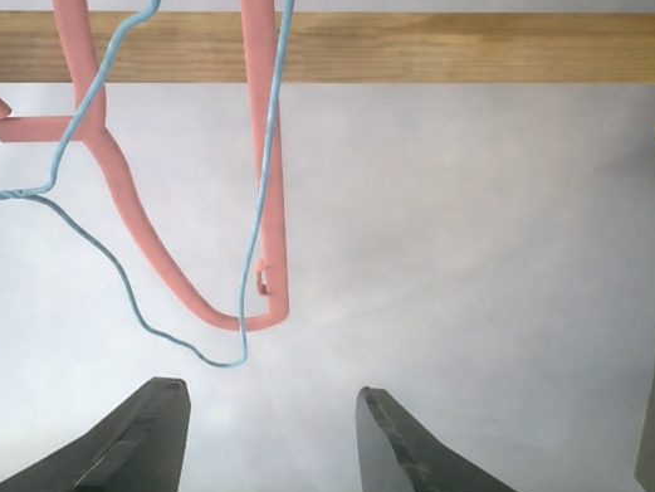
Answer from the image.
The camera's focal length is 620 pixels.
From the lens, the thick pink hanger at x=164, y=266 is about 44.8 cm away.
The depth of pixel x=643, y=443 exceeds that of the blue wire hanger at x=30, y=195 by 32.8 cm.
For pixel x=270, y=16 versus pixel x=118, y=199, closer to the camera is pixel x=270, y=16.
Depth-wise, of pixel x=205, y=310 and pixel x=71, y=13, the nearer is pixel x=71, y=13.
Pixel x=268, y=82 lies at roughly 33.7 cm from the camera.
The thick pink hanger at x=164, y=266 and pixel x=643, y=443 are 51.3 cm apart.
